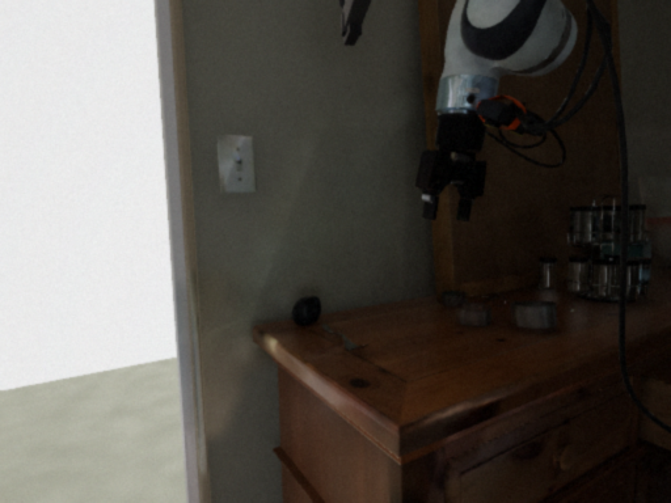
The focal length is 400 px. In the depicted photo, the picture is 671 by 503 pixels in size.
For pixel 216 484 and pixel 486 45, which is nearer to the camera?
pixel 486 45

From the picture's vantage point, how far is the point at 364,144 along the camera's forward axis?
1.005m

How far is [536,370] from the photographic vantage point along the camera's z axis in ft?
1.944

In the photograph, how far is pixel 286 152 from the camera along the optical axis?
90.0cm

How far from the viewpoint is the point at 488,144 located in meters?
1.107

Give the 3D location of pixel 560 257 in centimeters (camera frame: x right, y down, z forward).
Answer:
(70.1, 1.8, 126.0)

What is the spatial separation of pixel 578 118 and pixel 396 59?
0.699 meters

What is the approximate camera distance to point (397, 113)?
104.8 cm

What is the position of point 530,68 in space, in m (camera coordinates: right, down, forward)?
(0.265, -0.249, 0.549)

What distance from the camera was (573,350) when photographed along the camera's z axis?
0.669 m

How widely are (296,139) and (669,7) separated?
192.0cm

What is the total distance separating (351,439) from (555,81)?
1.227 m

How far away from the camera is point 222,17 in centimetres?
80.7

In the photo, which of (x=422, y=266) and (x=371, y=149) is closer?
(x=371, y=149)

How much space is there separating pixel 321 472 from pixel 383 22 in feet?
3.329

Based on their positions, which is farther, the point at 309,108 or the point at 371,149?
the point at 371,149

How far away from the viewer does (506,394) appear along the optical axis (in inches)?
21.08
